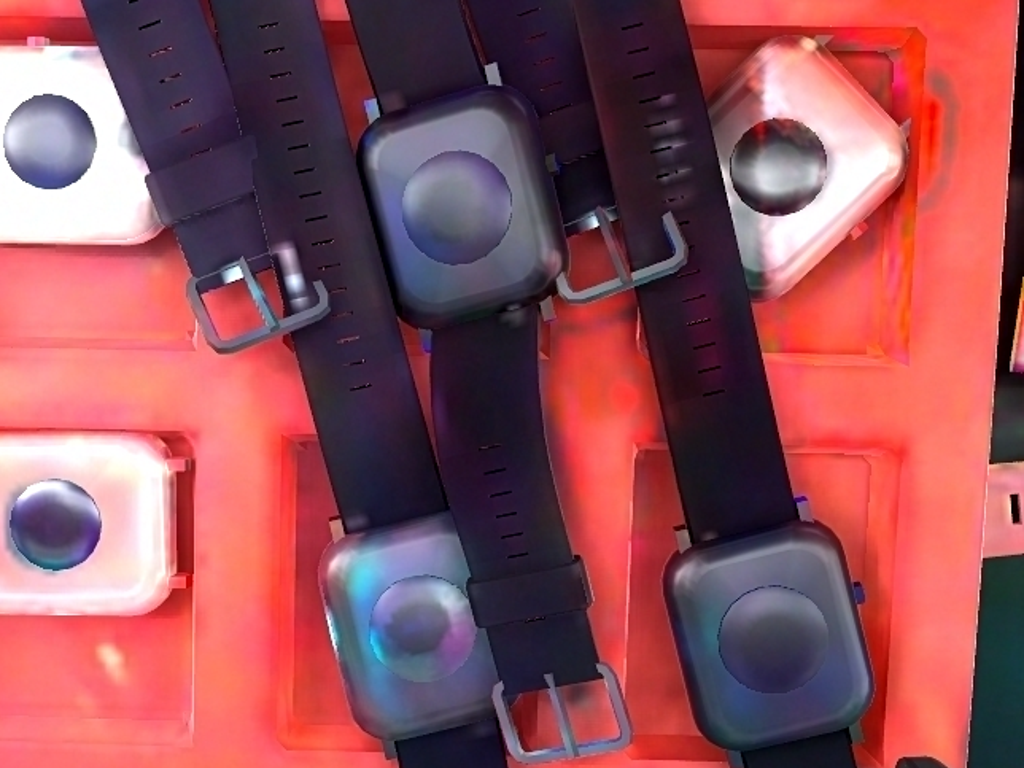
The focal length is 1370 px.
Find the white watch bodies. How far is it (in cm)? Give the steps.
Position in the image: (77, 508)
Endpoints: (69, 431), (69, 615)
Span in pixels = 615 − 431 = 184 px
True span ≈ 3.8 cm
Depth = focal length × true span / span in pixels = 1370 × 3.8 / 184 = 28.3 cm
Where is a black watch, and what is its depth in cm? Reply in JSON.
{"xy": [789, 592], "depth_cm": 26.9}
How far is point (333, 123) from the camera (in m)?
0.27
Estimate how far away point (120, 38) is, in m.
0.26
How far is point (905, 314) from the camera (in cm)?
27.1
